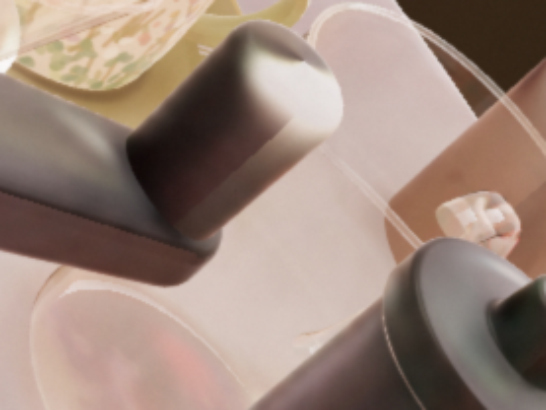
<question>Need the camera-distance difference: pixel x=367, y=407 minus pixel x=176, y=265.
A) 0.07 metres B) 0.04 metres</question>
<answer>A</answer>
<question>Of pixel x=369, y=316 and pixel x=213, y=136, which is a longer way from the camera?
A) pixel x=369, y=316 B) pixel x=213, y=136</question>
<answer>A</answer>
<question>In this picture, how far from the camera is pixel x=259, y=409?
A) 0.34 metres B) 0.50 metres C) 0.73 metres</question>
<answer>B</answer>
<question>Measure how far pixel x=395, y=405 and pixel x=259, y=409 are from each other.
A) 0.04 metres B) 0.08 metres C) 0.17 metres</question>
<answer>A</answer>
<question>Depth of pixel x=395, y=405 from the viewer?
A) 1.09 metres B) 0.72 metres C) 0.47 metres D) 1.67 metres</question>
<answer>C</answer>
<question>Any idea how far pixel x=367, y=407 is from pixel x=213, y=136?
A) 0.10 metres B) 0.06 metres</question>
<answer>A</answer>
